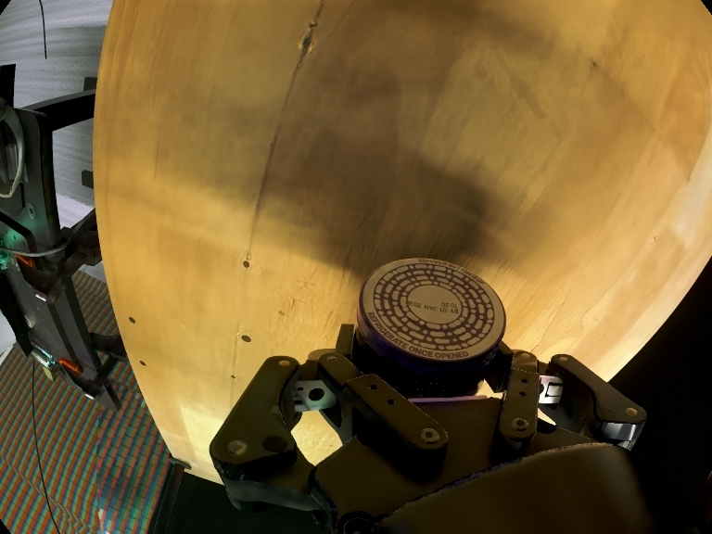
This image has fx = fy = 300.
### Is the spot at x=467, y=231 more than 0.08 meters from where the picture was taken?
yes

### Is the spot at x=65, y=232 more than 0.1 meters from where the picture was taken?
yes

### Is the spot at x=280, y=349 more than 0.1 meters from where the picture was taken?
yes

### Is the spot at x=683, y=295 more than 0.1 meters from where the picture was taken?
yes

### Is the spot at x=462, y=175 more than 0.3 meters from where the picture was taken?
no

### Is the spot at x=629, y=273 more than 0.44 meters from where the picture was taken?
no

